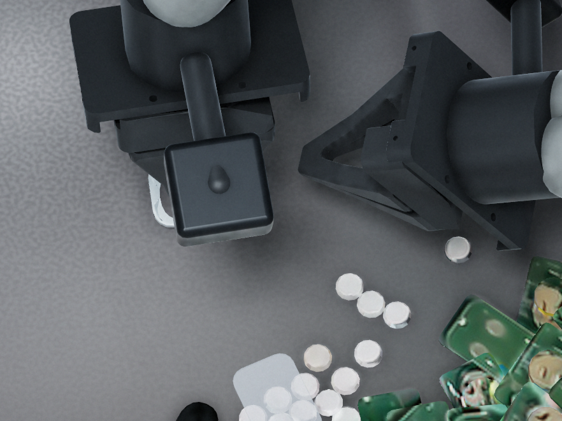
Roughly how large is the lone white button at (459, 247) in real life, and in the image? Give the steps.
Physical size ~ 1.3 cm
Edge pixels: (448, 259), (467, 240)
Size in pixels = sqrt((467 - 448)**2 + (259 - 240)**2) = 27 px
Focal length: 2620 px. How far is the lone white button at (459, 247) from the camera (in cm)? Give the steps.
Depth = focal length * physical size / size in pixels = 2620 * 1.3 / 27 = 126.1 cm
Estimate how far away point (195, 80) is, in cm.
114.1
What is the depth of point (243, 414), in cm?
124.9
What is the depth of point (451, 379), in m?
1.25
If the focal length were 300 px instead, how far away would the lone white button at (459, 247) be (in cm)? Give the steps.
Depth = focal length * physical size / size in pixels = 300 * 1.3 / 27 = 14.4 cm
